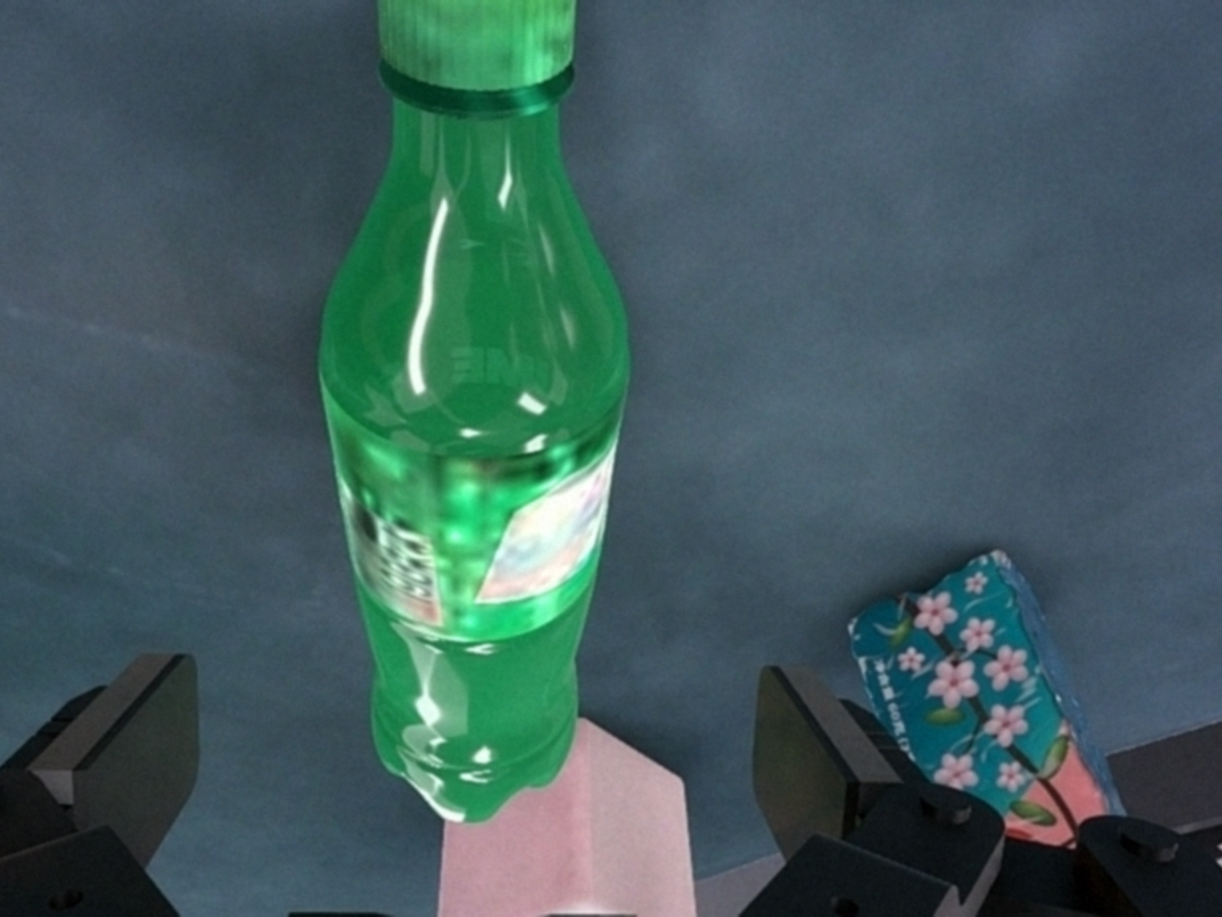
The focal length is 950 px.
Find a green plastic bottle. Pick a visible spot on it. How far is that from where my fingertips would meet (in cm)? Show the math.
Where the fingertips would meet: pixel (481, 702), depth ≈ 15.1 cm
Green plastic bottle: pixel (443, 306), depth ≈ 16.2 cm
Forward = object depth − fingertip depth = 16.2 − 15.1 = 1.1 cm
Right of the fingertips ≈ -0.7 cm
Down from the fingertips ≈ -6.5 cm
Straight-line distance = √(forward² + right² + down²) = √(1.1² + (-0.7)² + (-6.5)²) = 6.6 cm
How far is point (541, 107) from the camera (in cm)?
14.7
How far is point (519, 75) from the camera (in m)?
0.142
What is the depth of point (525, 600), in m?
0.210
